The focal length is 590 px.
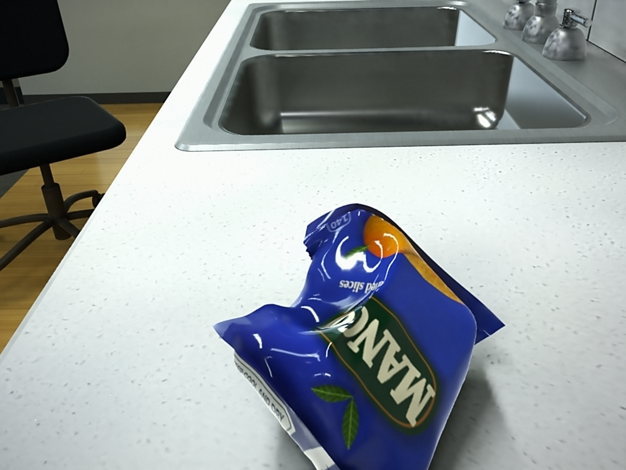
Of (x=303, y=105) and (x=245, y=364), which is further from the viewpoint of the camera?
(x=303, y=105)

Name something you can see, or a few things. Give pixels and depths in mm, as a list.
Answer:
- blue snack bag [379, 371]: 242 mm
- swivel chair [42, 132]: 1730 mm
- tap handle [570, 19]: 829 mm

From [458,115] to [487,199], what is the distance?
1.734 feet

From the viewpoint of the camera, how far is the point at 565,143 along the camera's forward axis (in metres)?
0.595

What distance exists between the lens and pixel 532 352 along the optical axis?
0.334 metres

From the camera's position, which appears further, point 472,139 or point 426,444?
point 472,139

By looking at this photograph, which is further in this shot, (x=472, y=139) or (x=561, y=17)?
(x=561, y=17)

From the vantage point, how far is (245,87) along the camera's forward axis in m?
0.901

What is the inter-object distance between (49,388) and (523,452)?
244 mm

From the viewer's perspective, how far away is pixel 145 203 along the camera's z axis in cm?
50.2

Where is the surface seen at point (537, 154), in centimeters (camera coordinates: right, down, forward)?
(21.7, -7.8, 57.2)

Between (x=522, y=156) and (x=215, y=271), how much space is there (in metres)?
0.326

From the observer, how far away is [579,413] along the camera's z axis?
0.295m

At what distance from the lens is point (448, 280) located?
319mm

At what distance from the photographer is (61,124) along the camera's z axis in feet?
5.854

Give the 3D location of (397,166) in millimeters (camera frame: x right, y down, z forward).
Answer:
(79, -64, 555)

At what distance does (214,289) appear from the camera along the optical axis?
1.291 feet

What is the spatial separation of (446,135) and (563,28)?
375mm
